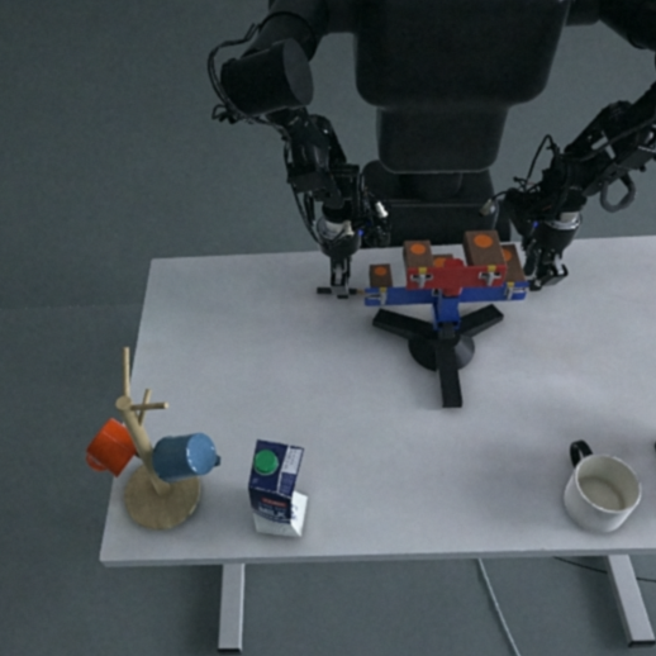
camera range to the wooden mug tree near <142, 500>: 43.1 inches
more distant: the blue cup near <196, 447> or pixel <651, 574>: pixel <651, 574>
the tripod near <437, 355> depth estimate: 48.0 inches
